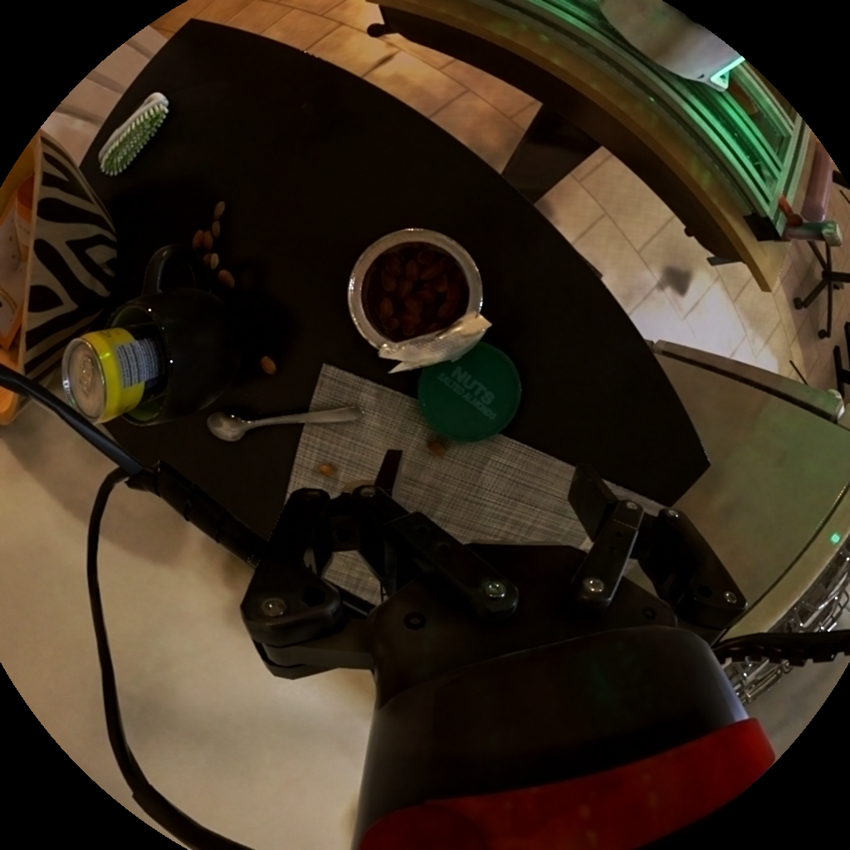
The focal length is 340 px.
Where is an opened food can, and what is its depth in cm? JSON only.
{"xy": [412, 350], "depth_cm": 20.8}
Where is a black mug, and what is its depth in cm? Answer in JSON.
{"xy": [197, 370], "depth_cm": 19.1}
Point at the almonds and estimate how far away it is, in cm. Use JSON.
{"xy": [383, 313], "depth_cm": 22.5}
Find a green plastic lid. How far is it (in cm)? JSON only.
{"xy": [464, 410], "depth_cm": 28.1}
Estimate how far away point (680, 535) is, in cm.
9.2
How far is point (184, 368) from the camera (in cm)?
17.9
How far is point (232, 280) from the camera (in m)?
0.246
